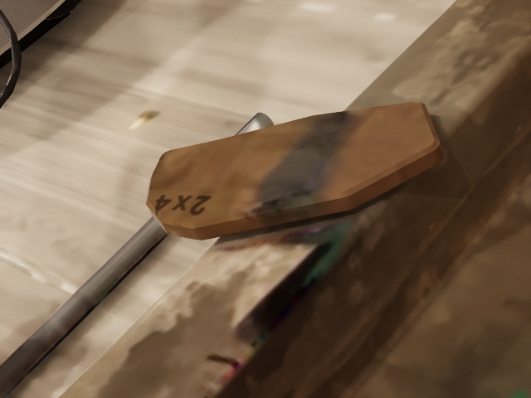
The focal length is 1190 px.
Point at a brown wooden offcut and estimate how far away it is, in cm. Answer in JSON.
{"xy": [282, 191], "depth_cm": 70.3}
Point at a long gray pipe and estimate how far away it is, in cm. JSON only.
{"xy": [74, 314], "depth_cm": 97.9}
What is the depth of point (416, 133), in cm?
69.7
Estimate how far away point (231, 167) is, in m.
0.744
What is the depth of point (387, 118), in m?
0.721
